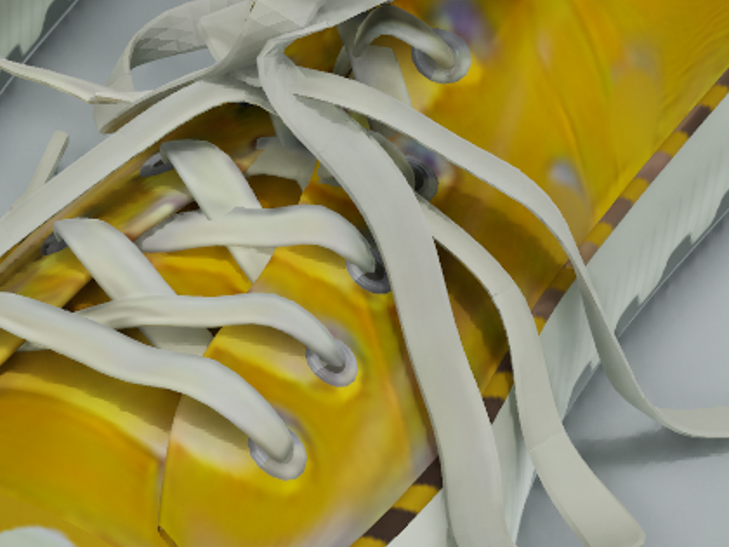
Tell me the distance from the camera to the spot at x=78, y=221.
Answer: 487 mm
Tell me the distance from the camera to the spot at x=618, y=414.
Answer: 534 mm
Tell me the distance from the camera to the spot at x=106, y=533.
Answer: 451 mm
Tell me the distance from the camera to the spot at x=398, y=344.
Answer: 484 mm
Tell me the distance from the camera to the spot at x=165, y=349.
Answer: 470 mm
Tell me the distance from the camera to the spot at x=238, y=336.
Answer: 472 mm
